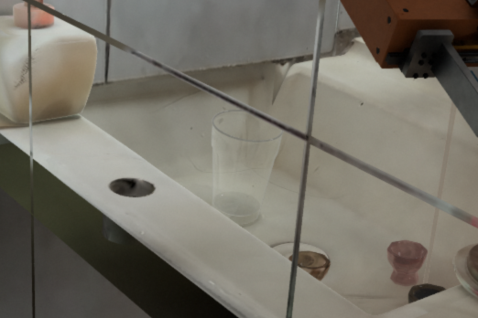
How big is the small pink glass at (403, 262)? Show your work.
Actual size ≈ 4.0 cm
Edges: (399, 283), (409, 241)
Size in the image = √((409 - 399)² + (283 - 241)²) = 43 px
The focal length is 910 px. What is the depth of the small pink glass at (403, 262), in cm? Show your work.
Depth = focal length · actual size / size in the image = 910 · 4.0 / 43 = 84.7 cm
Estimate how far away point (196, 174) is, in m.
0.993
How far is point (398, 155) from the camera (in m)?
0.926
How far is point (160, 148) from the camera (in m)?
0.972
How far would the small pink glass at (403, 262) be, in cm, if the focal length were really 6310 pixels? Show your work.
Depth = focal length · actual size / size in the image = 6310 · 4.0 / 43 = 587.0 cm
